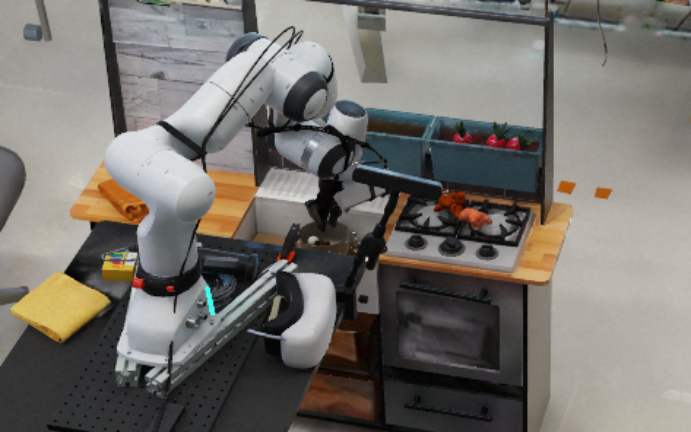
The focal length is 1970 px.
camera to the salmon pink toy at <479, 222> distance pls
Reply in plain English.
Roughly 4.32 m from the viewpoint.
Depth of the headset at <310, 301> from the viewer? Reply in plain English.
Maybe 3.84 m.
Measured from the camera, is point <164, 148> farther than the drawer at <475, 409>?
nope
